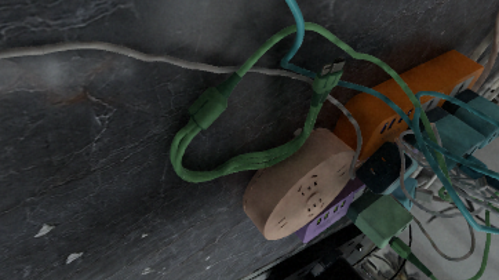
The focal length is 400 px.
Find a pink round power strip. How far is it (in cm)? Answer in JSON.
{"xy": [306, 177], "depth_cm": 29.2}
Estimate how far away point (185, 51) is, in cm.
18.8
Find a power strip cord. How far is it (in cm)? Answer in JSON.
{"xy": [491, 64], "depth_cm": 40.9}
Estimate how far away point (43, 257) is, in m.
0.225
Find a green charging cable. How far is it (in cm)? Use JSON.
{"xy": [212, 104], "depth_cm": 20.4}
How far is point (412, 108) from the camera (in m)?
0.328
